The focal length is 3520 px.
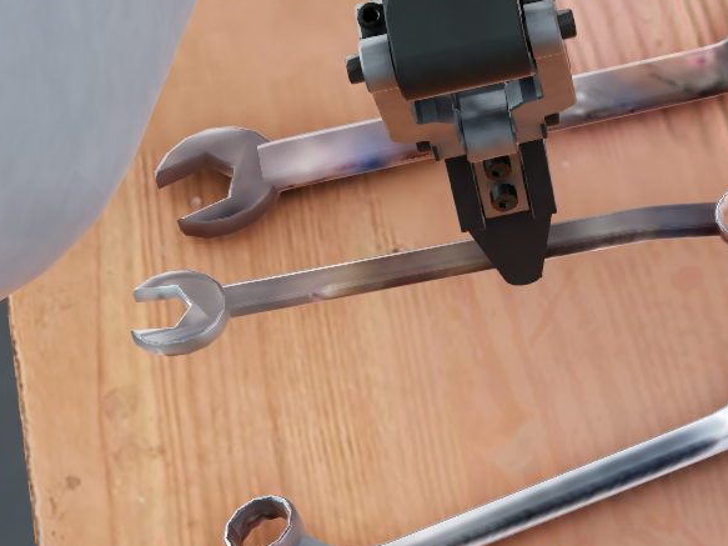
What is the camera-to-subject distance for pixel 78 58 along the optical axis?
38.3cm

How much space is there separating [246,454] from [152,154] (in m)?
0.10

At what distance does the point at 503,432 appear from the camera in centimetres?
78.8

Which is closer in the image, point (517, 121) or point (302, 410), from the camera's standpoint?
point (517, 121)

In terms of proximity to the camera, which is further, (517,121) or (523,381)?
(523,381)

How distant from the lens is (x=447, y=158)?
0.69 meters

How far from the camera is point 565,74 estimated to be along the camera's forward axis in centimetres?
65.6

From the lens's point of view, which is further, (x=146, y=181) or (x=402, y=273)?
(x=146, y=181)

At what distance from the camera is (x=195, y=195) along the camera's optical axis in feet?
2.78

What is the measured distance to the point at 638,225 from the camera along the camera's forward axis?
0.75 metres

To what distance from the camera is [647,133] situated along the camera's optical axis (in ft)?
2.73

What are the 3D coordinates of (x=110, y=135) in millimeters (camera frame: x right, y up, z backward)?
(-28, 15, -395)

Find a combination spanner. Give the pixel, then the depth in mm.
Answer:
(631, 79), 834 mm

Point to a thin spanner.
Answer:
[440,263]

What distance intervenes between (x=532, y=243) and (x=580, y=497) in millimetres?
65

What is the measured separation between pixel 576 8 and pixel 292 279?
146 mm

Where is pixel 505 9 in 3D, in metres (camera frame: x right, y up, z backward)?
(0.025, 0.047, -0.633)

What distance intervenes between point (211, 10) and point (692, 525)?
0.20 metres

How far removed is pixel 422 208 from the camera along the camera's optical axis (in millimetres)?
832
